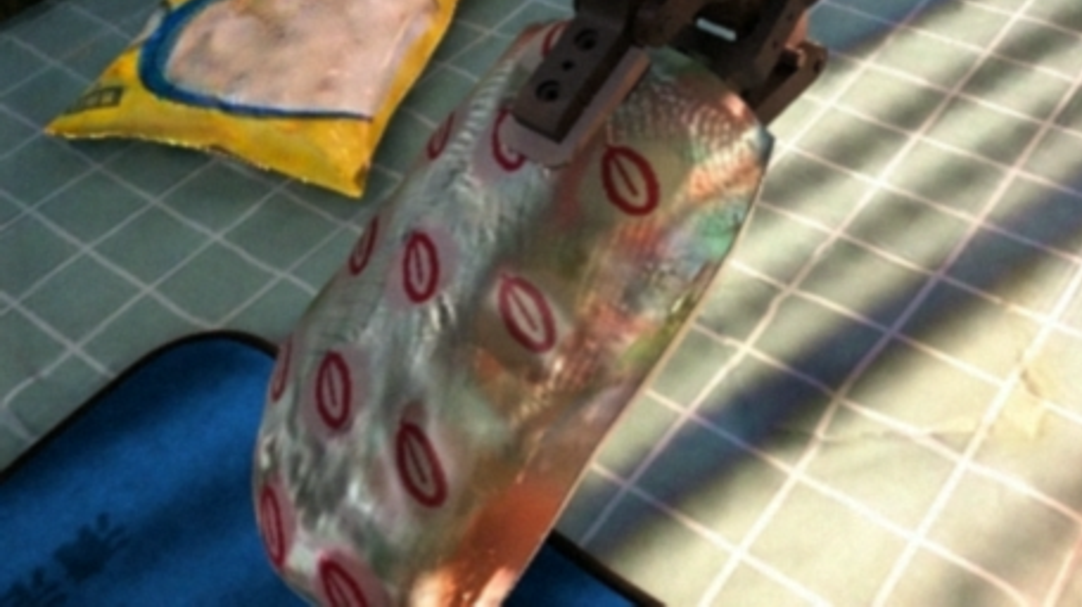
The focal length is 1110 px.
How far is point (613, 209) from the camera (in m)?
0.26
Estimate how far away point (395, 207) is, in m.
0.29
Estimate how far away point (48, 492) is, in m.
0.41
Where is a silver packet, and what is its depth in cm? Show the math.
Location: (558, 280)
Edge pixels: (306, 600), (680, 52)
Span in pixels = sqrt((680 - 306)^2 + (600 - 52)^2) = 663 px
Actual span ≈ 15.7 cm
Depth = focal length * actual span / span in pixels = 1110 * 15.7 / 663 = 26.3 cm
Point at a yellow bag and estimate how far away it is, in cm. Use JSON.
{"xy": [262, 29], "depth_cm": 53.7}
